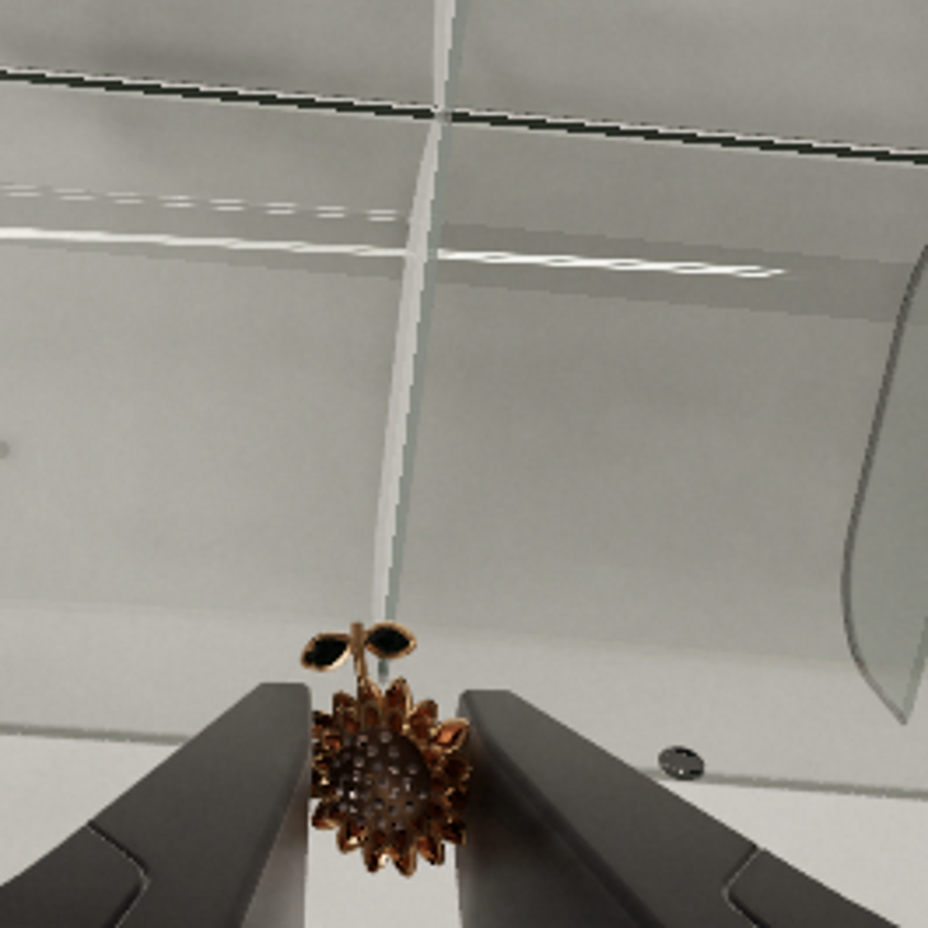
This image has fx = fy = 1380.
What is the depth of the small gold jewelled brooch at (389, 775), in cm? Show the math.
Real size ≈ 1.9 cm
Edges: (380, 620), (396, 871)
Apparent size = √((396 - 380)² + (871 - 620)²) = 252 px
Distance from the camera = focal length × real size / apparent size = 1380 × 1.9 / 252 = 10.4 cm
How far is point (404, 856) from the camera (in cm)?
10.4
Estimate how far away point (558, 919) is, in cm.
7.9
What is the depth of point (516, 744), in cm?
9.4
